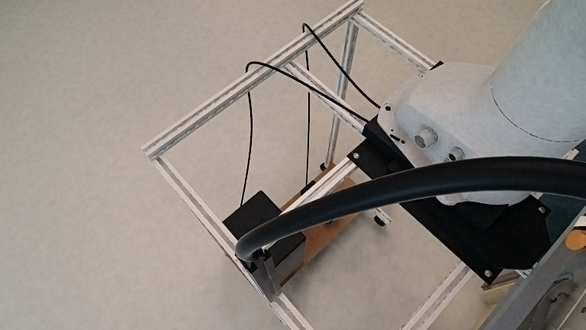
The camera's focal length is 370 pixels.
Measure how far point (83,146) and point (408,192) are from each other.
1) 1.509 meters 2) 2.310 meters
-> 1)
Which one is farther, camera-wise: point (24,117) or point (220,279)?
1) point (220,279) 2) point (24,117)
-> 2)
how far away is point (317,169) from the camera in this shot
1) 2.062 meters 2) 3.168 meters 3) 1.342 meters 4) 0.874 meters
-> 3)
